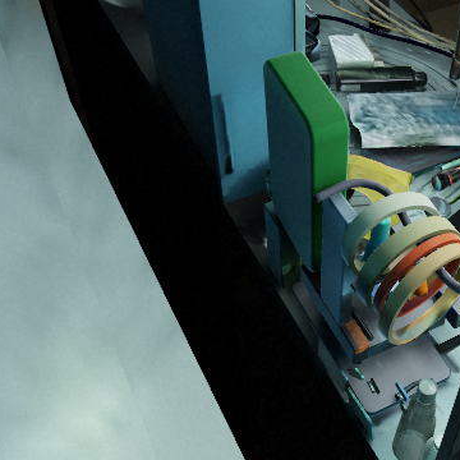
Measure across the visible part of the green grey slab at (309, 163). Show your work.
Real span ≈ 16.6 cm
Opposite edges: (302, 52), (317, 270)
Apparent span = √((317 − 302)² + (270 − 52)²) = 219 px
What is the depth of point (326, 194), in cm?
46.9
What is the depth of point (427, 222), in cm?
44.9
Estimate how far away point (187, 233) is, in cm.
100.8
